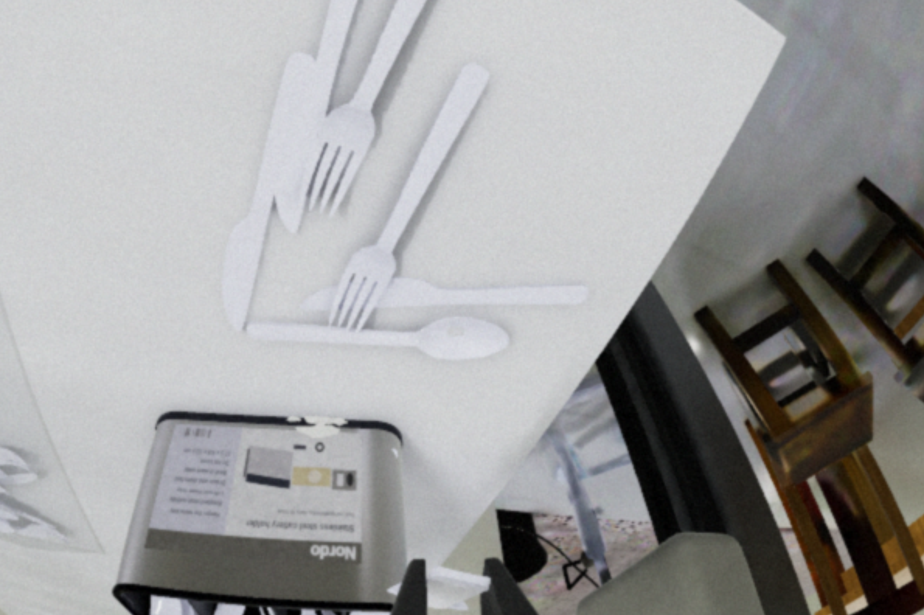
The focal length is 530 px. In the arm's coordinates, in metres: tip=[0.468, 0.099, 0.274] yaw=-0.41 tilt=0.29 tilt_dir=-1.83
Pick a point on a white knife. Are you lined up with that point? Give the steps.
White knife: pixel (424, 289)
Where the gripper would land: (415, 199)
Offset right in the picture ≈ 0.006 m
Offset up in the picture ≈ -0.053 m
Picture right, in the arm's axes = (cos(yaw), sin(yaw)) = (cos(-0.41), sin(-0.41)) = (0.917, -0.399)
Picture up, in the arm's axes = (-sin(yaw), cos(yaw)) = (0.399, 0.917)
Move = offset right * picture right + offset up * picture up = 0.006 * (0.917, -0.399) + (-0.053) * (0.399, 0.917) = (-0.016, -0.051) m
Goal = tip + move = (0.468, 0.099) + (-0.016, -0.051) = (0.452, 0.048) m
Length of the move = sqrt((-0.016)^2 + (-0.051)^2) = 0.053 m
Lined up (within 0.02 m)? 0.053 >= 0.02, so no
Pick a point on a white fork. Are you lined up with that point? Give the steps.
White fork: pixel (376, 258)
Where the gripper would land: (415, 199)
Offset right in the picture ≈ -0.020 m
Offset up in the picture ≈ -0.030 m
Picture right, in the arm's axes = (cos(yaw), sin(yaw)) = (cos(-0.41), sin(-0.41)) = (0.917, -0.399)
Picture up, in the arm's axes = (-sin(yaw), cos(yaw)) = (0.399, 0.917)
Move = offset right * picture right + offset up * picture up = -0.020 * (0.917, -0.399) + (-0.030) * (0.399, 0.917) = (-0.030, -0.020) m
Goal = tip + move = (0.468, 0.099) + (-0.030, -0.020) = (0.438, 0.079) m
Length of the move = sqrt((-0.030)^2 + (-0.020)^2) = 0.036 m
Lined up (within 0.02 m)? 0.036 >= 0.02, so no
